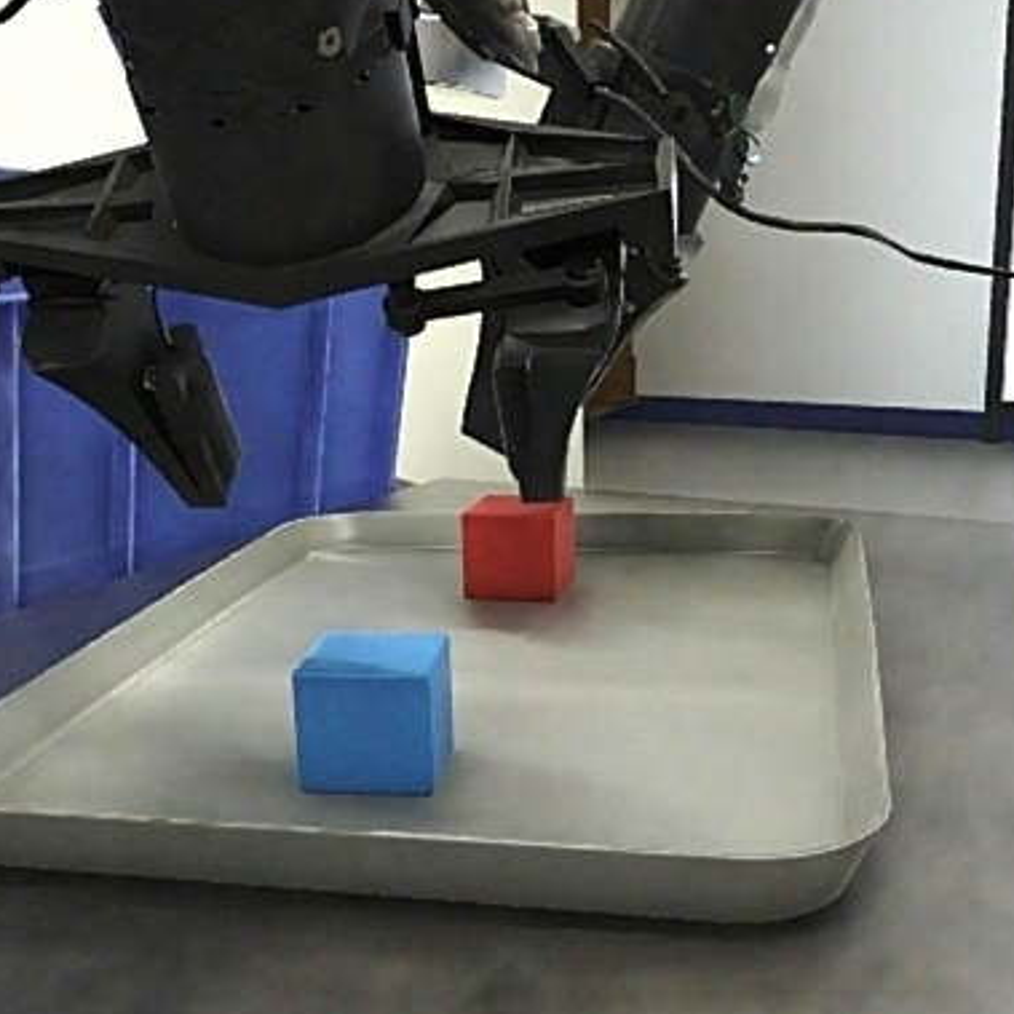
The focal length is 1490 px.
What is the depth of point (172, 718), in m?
0.468
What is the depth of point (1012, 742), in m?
0.431
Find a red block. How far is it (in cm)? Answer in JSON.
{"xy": [496, 547], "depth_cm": 58.2}
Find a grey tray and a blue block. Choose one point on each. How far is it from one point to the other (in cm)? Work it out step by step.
Grey tray: at (747, 763), depth: about 41.4 cm
Blue block: at (359, 739), depth: about 39.7 cm
Gap across the image: about 10.7 cm
Depth gap = 41.4 - 39.7 = 1.7 cm
Total distance = sqrt(gap across the image^2 + depth gap^2) = sqrt(10.7^2 + 1.7^2) = 10.8 cm
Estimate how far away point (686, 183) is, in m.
0.521
